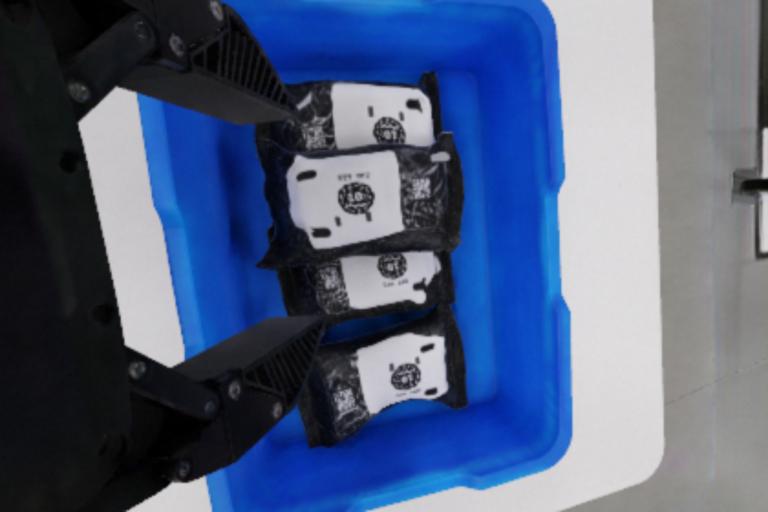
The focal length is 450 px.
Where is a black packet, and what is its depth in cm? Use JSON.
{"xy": [308, 185], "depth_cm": 26.3}
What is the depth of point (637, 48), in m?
0.430
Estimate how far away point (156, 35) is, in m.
0.104
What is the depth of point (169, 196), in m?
0.230
